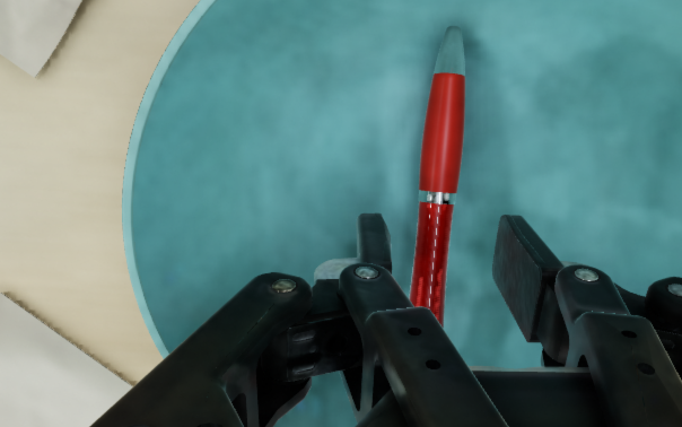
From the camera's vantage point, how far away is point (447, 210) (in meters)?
0.17

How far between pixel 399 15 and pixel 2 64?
0.14 m

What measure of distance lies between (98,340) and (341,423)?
111mm

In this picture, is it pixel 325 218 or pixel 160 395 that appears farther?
pixel 325 218

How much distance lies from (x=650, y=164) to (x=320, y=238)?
0.376ft

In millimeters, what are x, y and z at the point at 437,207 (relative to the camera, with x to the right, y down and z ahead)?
(30, -2, 173)

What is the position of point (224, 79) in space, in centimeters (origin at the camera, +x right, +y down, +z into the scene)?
(-3.3, -3.8, 15.6)

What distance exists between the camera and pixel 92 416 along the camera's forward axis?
0.24 meters

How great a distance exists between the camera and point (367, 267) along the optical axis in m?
0.12

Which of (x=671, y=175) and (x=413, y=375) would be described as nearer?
(x=413, y=375)

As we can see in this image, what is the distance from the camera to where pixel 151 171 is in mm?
141

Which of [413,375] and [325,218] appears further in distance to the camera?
[325,218]

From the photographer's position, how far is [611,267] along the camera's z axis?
0.635 ft

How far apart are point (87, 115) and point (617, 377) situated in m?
0.18

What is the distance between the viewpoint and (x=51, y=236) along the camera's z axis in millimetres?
213

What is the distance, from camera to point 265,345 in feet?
0.34

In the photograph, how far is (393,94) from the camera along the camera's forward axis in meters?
0.19

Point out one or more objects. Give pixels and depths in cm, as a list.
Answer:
- red pen [446, 93]: 17.0 cm
